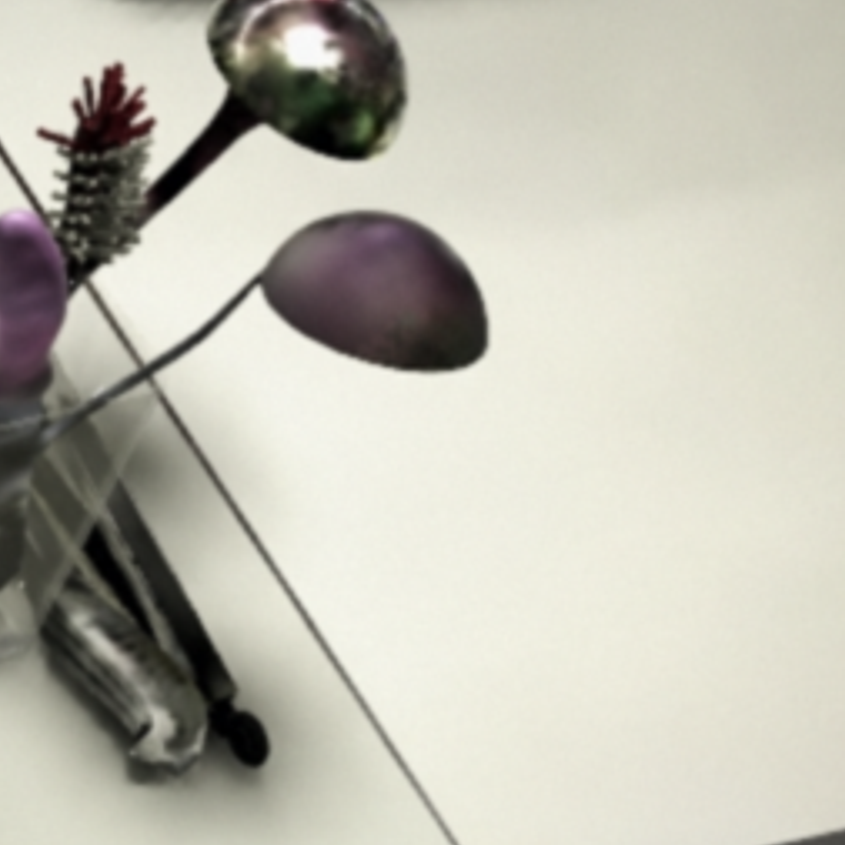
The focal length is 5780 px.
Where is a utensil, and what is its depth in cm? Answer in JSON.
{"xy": [115, 182], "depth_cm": 221.2}
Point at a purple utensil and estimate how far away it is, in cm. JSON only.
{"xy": [11, 392], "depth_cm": 214.2}
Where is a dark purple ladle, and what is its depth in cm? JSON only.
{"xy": [419, 308], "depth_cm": 215.0}
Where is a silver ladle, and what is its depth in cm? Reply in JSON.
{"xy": [305, 51], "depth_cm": 222.5}
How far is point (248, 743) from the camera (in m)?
2.311
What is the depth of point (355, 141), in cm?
223.7
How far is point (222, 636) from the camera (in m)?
2.372
